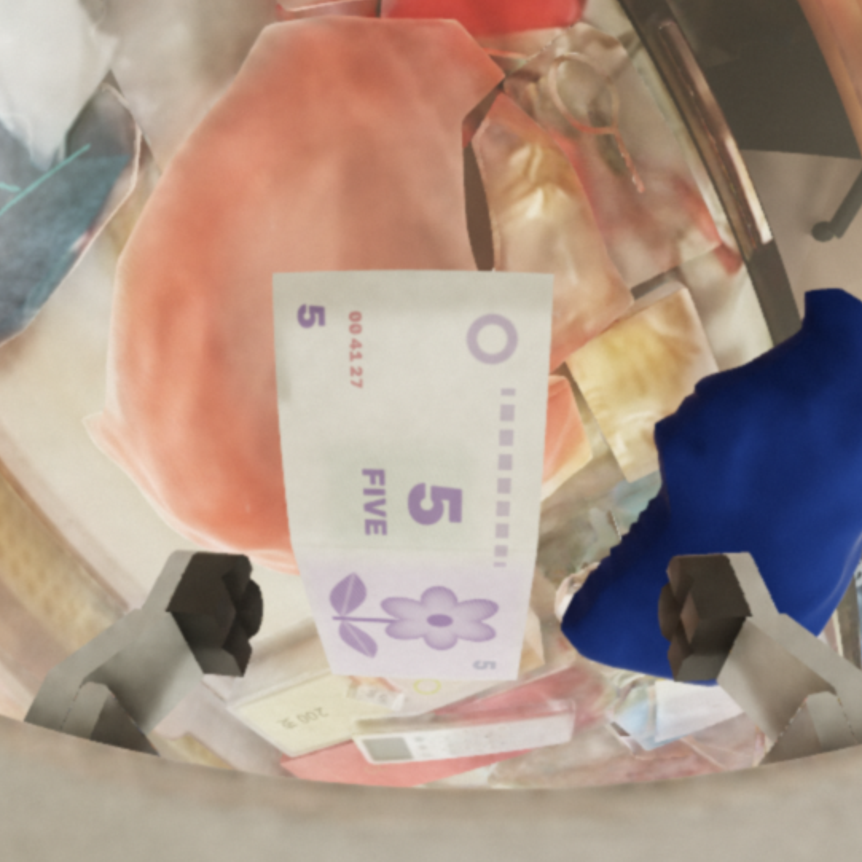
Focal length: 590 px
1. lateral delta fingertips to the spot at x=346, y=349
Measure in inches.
1.0 left
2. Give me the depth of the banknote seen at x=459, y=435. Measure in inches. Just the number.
5.3
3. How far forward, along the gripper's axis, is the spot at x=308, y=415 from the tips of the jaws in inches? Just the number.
1.6
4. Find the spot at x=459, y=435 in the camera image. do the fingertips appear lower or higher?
lower
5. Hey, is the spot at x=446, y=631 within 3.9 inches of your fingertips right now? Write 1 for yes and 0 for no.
1
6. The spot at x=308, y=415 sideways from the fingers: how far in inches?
1.4 left
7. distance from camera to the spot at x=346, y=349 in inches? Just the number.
5.0
